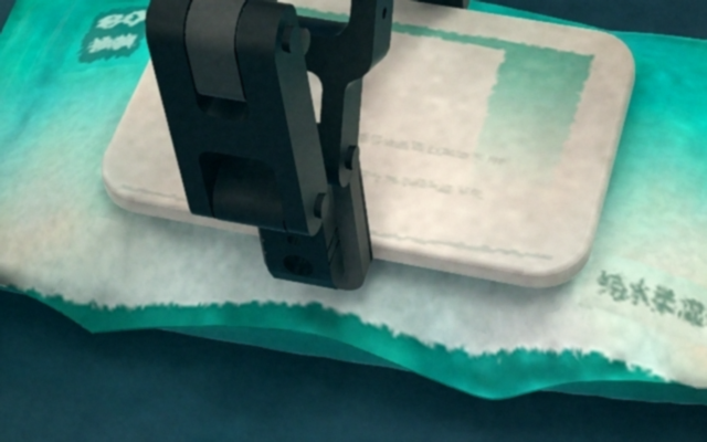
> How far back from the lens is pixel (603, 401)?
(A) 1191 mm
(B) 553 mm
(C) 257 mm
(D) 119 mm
(B)
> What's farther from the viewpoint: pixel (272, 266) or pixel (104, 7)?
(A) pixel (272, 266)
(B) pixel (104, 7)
(B)
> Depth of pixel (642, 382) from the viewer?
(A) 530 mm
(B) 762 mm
(A)
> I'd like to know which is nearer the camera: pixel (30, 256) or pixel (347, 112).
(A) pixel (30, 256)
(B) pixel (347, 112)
(B)
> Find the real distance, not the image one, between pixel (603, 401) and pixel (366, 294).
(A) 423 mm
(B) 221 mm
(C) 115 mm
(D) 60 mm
(D)
